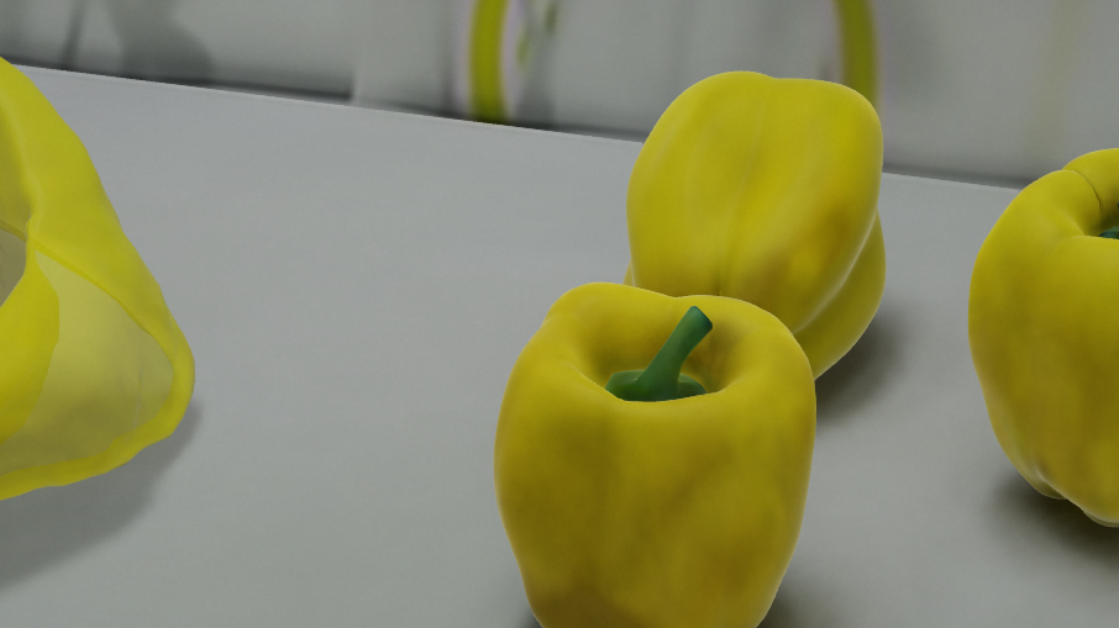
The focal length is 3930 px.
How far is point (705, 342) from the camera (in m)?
0.906
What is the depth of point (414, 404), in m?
1.039
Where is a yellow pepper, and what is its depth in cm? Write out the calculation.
Position in the image: (679, 406)
Edge pixels: (492, 457), (806, 496)
Span in pixels = √((806 - 492)² + (496 - 457)²) = 316 px
Physical span ≈ 7.2 cm
Distance from the camera = focal length × physical span / span in pixels = 3930 × 7.2 / 316 = 89.5 cm
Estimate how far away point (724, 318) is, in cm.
90.6
